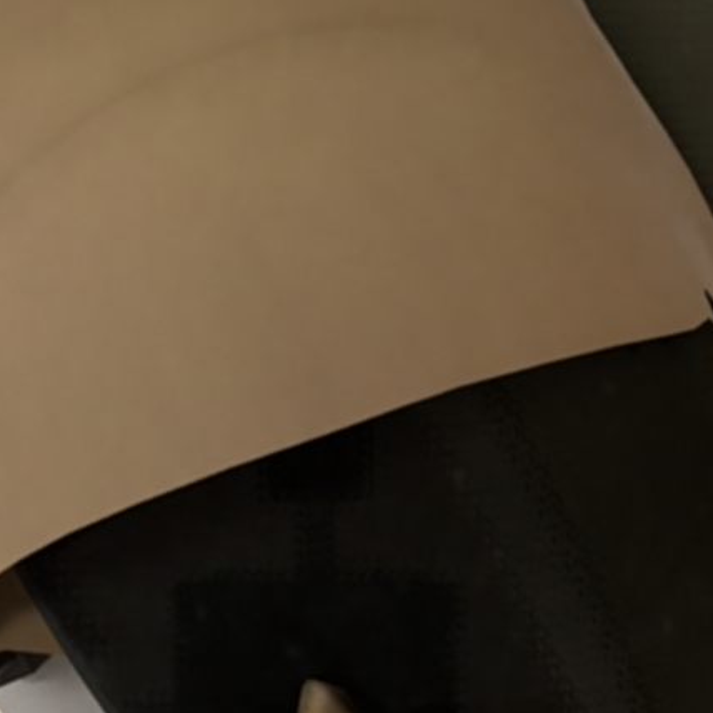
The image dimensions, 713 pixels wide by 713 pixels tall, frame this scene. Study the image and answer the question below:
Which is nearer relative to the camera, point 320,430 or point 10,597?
point 320,430

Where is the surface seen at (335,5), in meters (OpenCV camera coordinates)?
(-0.002, -0.041, 0.062)

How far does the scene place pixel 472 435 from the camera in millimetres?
107

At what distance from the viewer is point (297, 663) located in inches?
4.00

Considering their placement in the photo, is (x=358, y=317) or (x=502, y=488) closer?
(x=358, y=317)

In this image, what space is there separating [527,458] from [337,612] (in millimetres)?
45

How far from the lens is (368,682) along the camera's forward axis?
0.336ft

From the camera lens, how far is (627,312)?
0.064 metres

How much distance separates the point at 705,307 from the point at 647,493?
4.5 centimetres

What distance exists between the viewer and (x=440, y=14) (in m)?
0.068

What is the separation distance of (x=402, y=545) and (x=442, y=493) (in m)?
0.012

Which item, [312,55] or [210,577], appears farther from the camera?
[210,577]

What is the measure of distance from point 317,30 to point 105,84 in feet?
0.080

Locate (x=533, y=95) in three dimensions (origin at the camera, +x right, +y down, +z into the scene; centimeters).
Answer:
(2.4, -3.4, 7.1)

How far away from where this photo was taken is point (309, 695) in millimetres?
96

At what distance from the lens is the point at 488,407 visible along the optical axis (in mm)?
107

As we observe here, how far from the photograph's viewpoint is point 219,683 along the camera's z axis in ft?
0.329
